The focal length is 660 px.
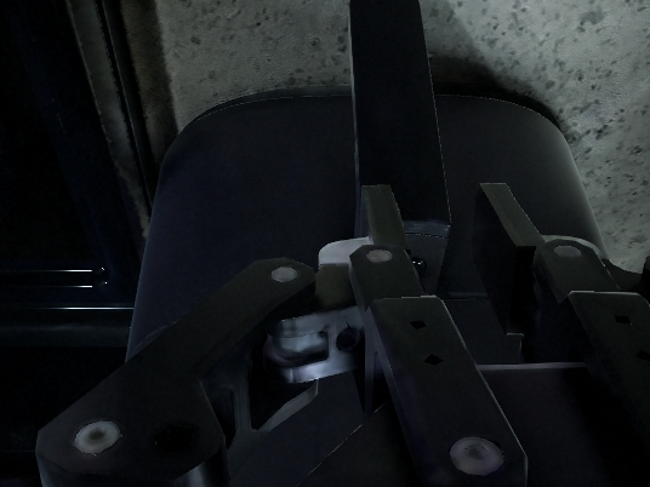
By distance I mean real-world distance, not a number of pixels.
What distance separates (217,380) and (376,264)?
0.039 metres

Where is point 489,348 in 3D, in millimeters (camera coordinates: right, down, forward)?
(64, 41, 262)

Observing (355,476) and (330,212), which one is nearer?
(355,476)

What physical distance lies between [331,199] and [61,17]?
0.141 metres

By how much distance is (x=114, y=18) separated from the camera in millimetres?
348

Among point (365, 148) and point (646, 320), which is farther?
point (365, 148)

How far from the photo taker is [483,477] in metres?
0.072

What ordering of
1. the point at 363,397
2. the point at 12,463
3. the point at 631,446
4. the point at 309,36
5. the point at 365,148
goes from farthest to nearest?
the point at 12,463, the point at 309,36, the point at 365,148, the point at 363,397, the point at 631,446

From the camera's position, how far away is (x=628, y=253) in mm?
499

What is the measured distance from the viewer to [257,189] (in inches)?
12.62

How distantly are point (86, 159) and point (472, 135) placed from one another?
19.9 centimetres

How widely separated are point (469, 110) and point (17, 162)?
9.57 inches

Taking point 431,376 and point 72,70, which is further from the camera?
point 72,70

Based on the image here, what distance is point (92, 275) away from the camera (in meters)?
0.421

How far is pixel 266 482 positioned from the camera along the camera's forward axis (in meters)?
0.228

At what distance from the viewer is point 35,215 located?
0.384 metres

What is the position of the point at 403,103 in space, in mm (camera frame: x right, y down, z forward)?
(31, -56, 264)

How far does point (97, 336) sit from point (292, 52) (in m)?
0.224

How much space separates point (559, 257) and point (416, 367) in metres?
0.051

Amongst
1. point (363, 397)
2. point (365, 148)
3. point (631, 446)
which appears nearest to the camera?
point (631, 446)

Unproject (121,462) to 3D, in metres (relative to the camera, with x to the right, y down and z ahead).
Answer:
(-0.025, 0.026, 0.080)

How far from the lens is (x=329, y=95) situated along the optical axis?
1.235 ft

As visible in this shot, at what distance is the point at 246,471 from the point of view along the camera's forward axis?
23.2 centimetres
